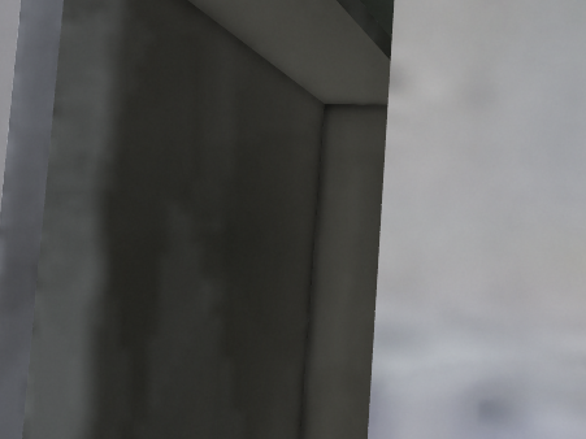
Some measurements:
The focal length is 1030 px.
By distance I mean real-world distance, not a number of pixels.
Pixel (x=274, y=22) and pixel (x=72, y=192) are 8.3 in apart.
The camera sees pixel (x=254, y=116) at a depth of 30.3 in.
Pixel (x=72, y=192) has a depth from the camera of 21.5 in.
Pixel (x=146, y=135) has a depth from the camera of 24.3 in.
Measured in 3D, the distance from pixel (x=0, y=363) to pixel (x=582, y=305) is 6.4 in.
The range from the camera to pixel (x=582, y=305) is 9.4 in.
